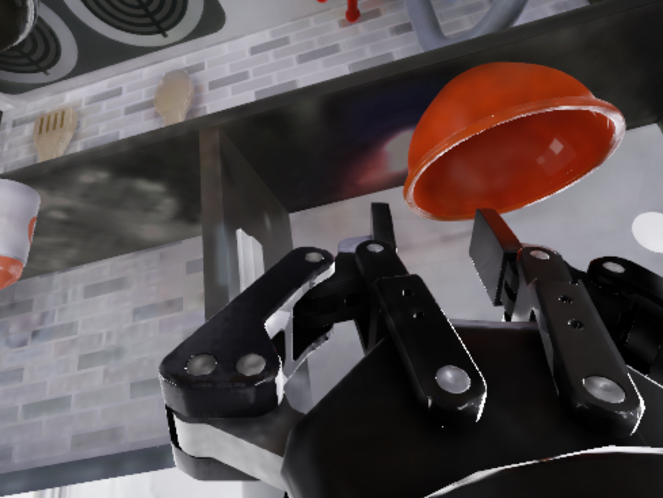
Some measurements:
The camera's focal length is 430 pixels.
Of the wooden spoon at (176, 86) and the white shaker at (12, 219), nearest the camera position is the white shaker.
Between the wooden spatula at (57, 128) and the orange bowl at (477, 145), the greater distance from the camera belongs to the wooden spatula.
Of the spot at (334, 304) and the spot at (473, 147), the one nearer the lens is the spot at (334, 304).
The spot at (72, 61) appears at a camera distance of 41.6 cm.
